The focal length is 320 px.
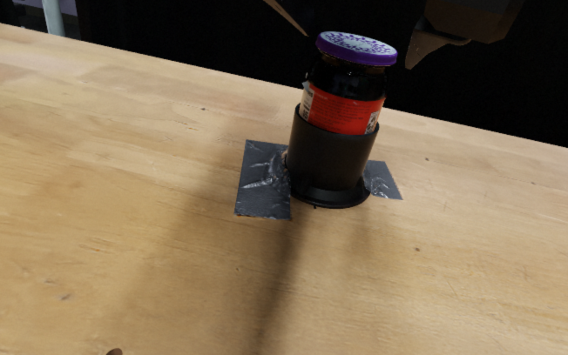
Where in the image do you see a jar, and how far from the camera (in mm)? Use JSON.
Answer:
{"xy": [338, 89], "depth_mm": 243}

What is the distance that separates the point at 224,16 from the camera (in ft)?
2.32

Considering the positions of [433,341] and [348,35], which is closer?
[433,341]

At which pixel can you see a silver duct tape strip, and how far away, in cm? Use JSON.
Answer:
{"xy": [260, 194], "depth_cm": 28.9}

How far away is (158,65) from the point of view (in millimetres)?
503

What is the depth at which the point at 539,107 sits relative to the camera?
717 millimetres

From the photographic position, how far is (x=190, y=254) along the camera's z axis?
0.740 ft

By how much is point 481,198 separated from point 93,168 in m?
0.39

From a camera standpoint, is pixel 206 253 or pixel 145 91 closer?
pixel 206 253

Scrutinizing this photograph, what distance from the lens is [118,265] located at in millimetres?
210

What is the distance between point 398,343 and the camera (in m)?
0.20

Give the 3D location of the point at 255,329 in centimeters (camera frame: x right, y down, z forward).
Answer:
(-1.7, 9.0, 19.1)

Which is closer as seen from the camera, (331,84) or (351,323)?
(351,323)

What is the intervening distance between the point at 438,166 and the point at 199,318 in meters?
0.32

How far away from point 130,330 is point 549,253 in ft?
1.13

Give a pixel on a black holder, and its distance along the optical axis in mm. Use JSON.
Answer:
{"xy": [322, 153], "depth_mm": 272}

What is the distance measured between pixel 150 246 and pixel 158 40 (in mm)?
708

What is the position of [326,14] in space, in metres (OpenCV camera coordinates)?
(0.089, -0.345, 0.655)

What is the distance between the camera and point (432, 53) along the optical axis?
0.70 metres

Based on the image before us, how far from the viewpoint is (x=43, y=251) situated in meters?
0.21
